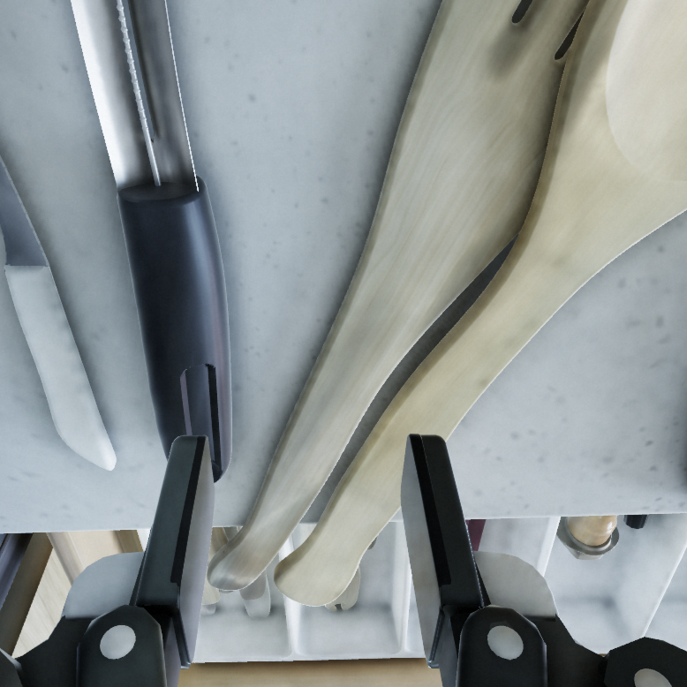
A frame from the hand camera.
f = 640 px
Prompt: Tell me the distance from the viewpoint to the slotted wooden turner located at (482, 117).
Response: Around 16.3 cm.

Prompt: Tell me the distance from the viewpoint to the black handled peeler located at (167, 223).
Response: Around 15.9 cm.

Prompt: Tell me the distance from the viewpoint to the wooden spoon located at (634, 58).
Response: Around 14.8 cm.

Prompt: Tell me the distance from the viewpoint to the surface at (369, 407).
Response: Around 23.1 cm.

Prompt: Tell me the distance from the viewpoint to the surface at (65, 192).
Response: Around 17.6 cm.

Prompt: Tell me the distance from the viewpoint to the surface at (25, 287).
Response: Around 18.8 cm.

